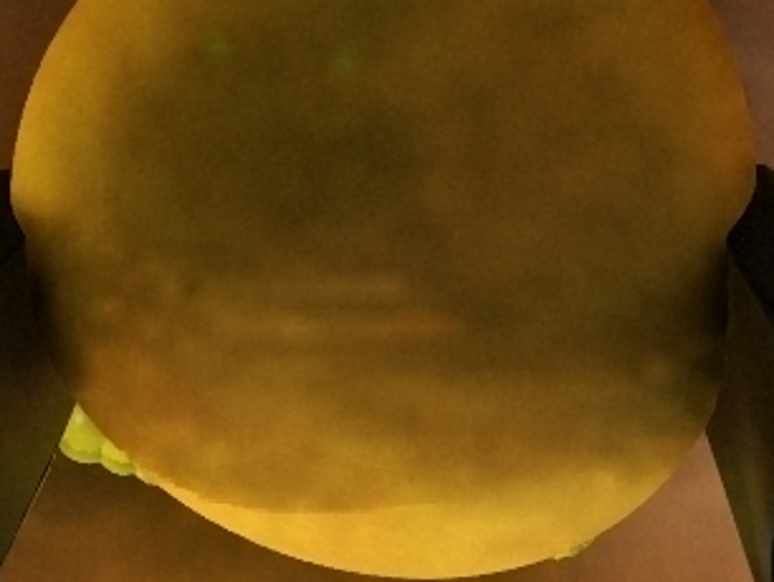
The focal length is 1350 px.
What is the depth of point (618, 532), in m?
0.173
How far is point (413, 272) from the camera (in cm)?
9.3
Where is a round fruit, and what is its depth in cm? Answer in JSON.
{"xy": [345, 84], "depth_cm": 9.3}
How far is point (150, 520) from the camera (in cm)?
17.2
